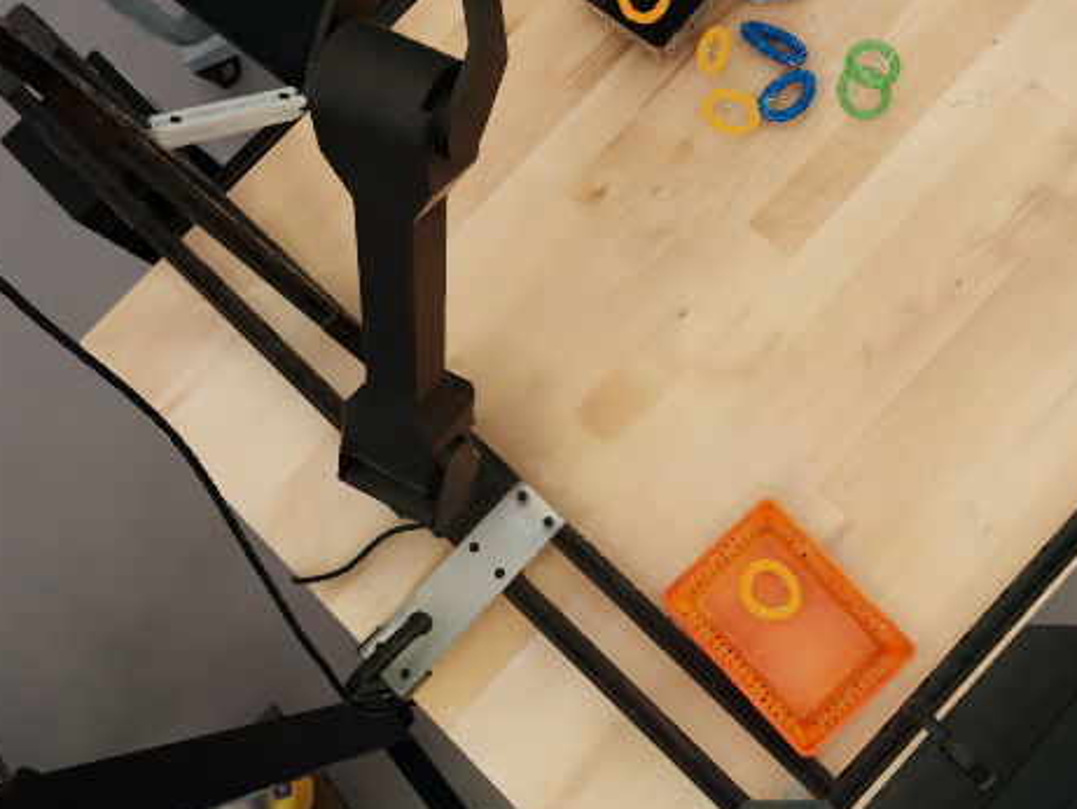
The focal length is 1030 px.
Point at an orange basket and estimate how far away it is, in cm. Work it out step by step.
Location: (788, 665)
Edges: (712, 547), (863, 706)
Size in the image = √((863 − 712)² + (706 − 547)²) = 219 px
Actual size ≈ 15.6 cm
Depth = focal length × actual size / size in the image = 1030 × 15.6 / 219 = 73.4 cm
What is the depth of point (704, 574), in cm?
78.8
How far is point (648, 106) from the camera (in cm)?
89.7
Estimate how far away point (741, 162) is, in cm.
87.8
